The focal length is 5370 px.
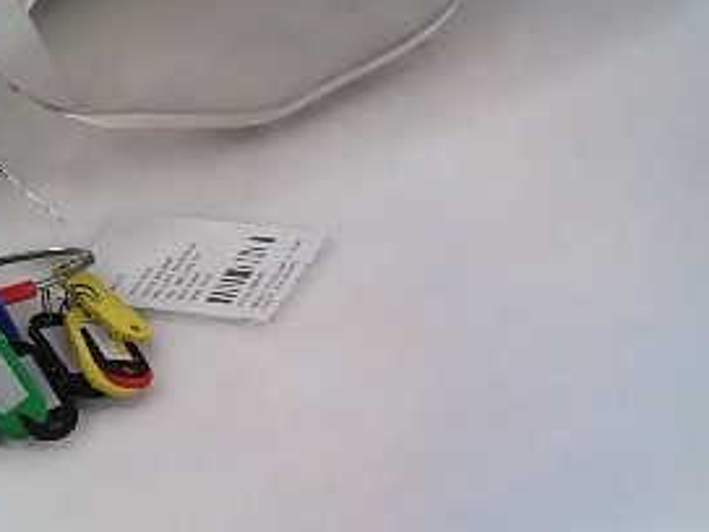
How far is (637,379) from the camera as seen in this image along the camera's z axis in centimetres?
189.1

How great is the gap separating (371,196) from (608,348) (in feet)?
0.482

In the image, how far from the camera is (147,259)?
6.595ft

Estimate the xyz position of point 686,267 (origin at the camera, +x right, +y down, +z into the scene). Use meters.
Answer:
(0.120, 0.000, 1.939)

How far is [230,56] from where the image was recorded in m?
2.116

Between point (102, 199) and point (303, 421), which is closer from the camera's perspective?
point (303, 421)

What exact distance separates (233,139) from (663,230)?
0.196m

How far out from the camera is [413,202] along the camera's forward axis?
200.8cm

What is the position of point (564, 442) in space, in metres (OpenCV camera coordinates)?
(0.073, 0.061, 1.872)

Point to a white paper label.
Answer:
(212, 285)

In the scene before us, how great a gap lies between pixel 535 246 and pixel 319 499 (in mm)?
151

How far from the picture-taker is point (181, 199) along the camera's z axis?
2.043 m

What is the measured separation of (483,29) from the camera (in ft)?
6.864

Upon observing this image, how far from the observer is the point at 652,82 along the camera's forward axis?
2.038 m

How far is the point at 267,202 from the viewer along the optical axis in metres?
2.029

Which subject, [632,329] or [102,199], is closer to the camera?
[632,329]

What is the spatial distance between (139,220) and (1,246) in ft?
0.181

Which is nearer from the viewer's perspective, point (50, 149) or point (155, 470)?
point (155, 470)
